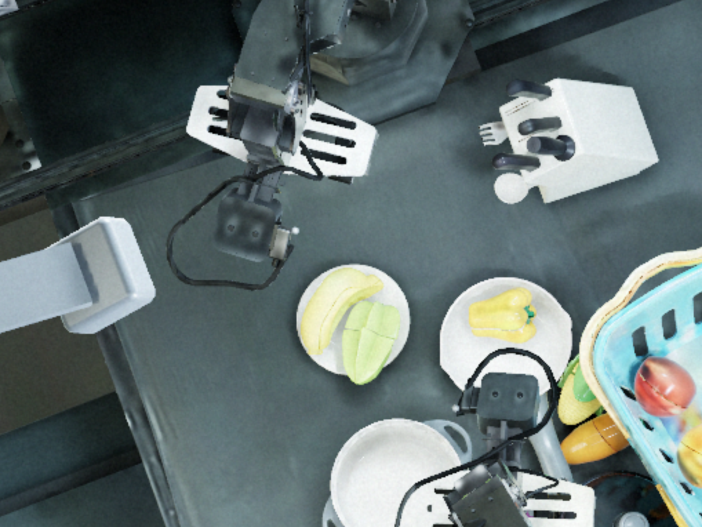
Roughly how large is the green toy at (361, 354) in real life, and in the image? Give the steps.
Real span ≈ 4.7 cm
Edges: (351, 379), (371, 331)
Span in pixels = √((371 - 351)² + (379 - 331)²) = 52 px
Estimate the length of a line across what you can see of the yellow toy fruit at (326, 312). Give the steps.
Real span ≈ 8.0 cm
Edges: (302, 339), (363, 273)
Span in pixels = √((363 - 302)² + (339 - 273)²) = 90 px
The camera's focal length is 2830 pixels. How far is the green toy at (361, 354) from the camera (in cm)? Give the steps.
Distance = focal length · real span / span in pixels = 2830 · 4.7 / 52 = 255.8 cm
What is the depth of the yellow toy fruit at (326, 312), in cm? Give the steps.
Distance = focal length · real span / span in pixels = 2830 · 8.0 / 90 = 251.6 cm
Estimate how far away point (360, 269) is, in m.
2.54
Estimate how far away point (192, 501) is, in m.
2.51
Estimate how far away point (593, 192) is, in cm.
255.6
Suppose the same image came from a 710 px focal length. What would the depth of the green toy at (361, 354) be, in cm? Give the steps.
Distance = focal length · real span / span in pixels = 710 · 4.7 / 52 = 64.2 cm
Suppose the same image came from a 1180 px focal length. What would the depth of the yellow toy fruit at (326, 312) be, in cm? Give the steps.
Distance = focal length · real span / span in pixels = 1180 · 8.0 / 90 = 104.9 cm
